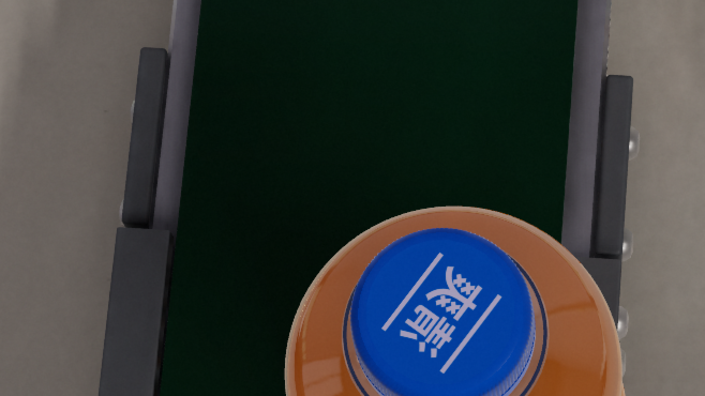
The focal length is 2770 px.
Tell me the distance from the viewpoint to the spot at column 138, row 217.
About 23.6 inches.
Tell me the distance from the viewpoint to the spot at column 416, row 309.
About 16.8 inches.
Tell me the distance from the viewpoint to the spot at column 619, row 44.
About 26.5 inches.
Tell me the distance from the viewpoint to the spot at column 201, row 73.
About 23.8 inches.
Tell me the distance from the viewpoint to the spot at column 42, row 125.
About 26.7 inches.
